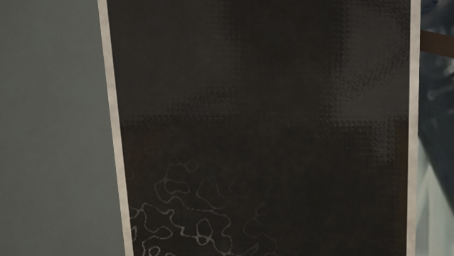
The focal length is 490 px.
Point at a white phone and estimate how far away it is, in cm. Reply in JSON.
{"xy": [253, 196], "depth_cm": 12.2}
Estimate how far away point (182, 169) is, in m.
0.120
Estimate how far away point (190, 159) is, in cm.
12.0
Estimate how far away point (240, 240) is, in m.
0.124
